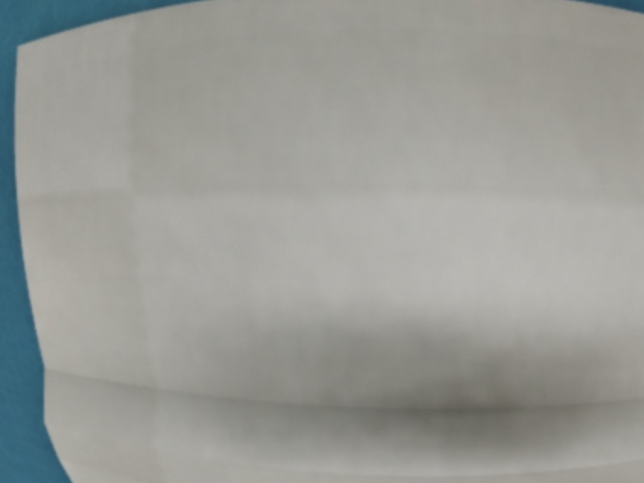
- the spot at (252,164) distance from lens (centimetres): 11
- the spot at (473,374) distance from lens (centimetres): 11
- the spot at (525,194) distance from lens (centimetres): 10
- the spot at (590,94) distance from lens (centimetres): 9
- the spot at (405,411) distance from lens (centimetres): 11
